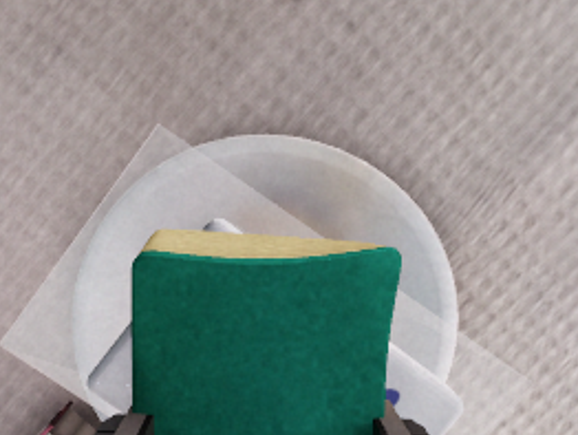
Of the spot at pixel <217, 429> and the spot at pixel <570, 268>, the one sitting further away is the spot at pixel <570, 268>.
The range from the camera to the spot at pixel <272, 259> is 128 millimeters.
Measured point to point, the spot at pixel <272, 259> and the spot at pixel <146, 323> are 32 millimeters apart.
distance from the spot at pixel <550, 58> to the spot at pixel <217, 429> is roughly 227 millimeters
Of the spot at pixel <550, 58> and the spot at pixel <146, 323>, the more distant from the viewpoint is the spot at pixel <550, 58>.
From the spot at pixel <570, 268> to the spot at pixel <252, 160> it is 158 millimeters.
